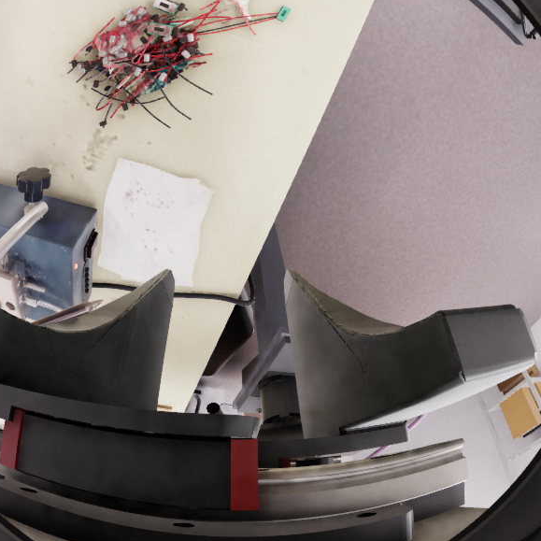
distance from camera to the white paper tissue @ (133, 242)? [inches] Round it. approx. 11 inches
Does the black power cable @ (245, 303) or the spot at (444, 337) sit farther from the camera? the black power cable @ (245, 303)
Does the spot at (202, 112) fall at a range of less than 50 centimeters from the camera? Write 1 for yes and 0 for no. 1
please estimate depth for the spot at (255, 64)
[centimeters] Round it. approx. 19 centimeters
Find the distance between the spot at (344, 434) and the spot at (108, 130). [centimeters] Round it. approx. 25 centimeters
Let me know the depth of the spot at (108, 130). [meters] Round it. approx. 0.20 meters
